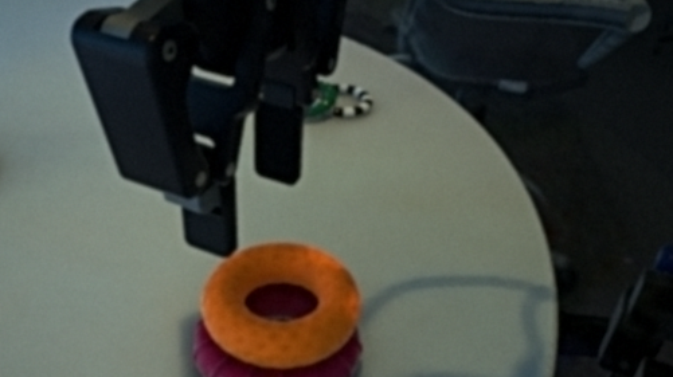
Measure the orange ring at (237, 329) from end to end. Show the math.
True size ≈ 8.6 cm
Opposite edges: (201, 305), (361, 305)
Size in the image = 361 - 201 = 160 px
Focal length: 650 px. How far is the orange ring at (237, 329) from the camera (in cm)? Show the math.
Distance from the camera = focal length · true size / size in the image = 650 · 8.6 / 160 = 34.9 cm
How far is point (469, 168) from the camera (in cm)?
55.1
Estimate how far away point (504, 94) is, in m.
1.771
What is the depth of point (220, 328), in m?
0.340
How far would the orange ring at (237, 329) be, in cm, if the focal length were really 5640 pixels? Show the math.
Distance from the camera = focal length · true size / size in the image = 5640 · 8.6 / 160 = 303.1 cm
